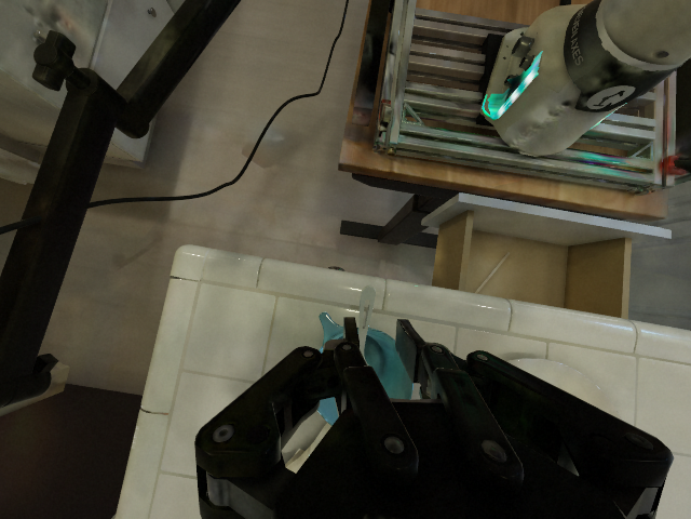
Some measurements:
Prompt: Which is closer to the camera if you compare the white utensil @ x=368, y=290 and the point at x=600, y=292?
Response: white utensil @ x=368, y=290

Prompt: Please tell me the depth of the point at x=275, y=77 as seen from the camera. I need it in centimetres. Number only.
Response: 131.1

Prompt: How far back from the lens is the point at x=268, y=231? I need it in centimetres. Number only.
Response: 122.6

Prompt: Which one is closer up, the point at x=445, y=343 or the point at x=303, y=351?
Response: point at x=303, y=351

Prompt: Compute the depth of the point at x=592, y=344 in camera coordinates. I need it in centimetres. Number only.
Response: 31.7

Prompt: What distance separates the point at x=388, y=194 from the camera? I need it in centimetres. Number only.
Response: 129.2

